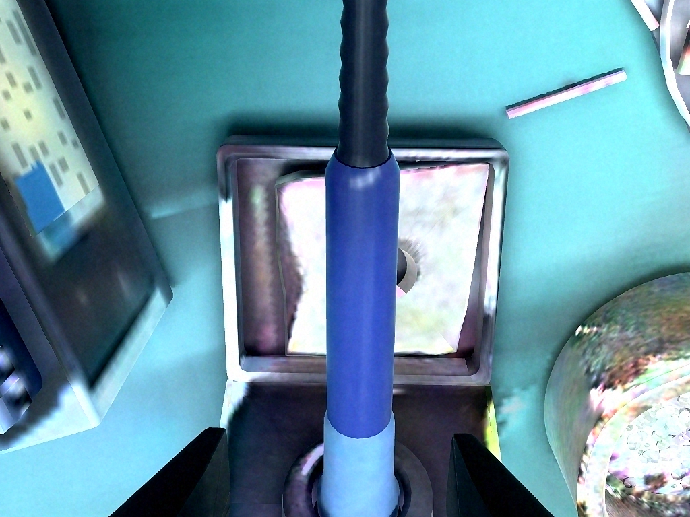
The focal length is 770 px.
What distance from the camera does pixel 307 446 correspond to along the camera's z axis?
0.24 meters

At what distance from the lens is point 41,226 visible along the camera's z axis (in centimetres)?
18.3

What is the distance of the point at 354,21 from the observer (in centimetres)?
12.6

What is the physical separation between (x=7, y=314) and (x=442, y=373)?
5.39 inches

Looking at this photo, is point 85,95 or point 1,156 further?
point 85,95

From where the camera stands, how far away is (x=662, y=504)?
27.9 centimetres

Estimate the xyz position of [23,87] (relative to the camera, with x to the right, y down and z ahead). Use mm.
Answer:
(-81, -43, 195)

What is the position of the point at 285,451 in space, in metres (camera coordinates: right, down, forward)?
(-0.018, 0.059, 0.235)

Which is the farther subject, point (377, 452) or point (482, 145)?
point (482, 145)

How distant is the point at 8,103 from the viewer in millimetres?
185

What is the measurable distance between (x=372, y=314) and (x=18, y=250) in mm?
79

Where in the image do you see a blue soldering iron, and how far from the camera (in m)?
(361, 240), 0.151 m

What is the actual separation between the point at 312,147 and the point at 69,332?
0.09m

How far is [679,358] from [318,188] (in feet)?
0.38

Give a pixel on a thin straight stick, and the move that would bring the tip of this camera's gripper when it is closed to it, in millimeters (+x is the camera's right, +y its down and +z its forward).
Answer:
(534, 105), offset (58, -77, 118)

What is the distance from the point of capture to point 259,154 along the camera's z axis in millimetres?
227

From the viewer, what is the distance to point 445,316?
0.25 metres

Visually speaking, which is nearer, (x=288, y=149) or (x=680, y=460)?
(x=288, y=149)

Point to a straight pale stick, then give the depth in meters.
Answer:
(650, 17), 0.222 meters

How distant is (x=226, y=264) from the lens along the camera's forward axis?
0.24 metres
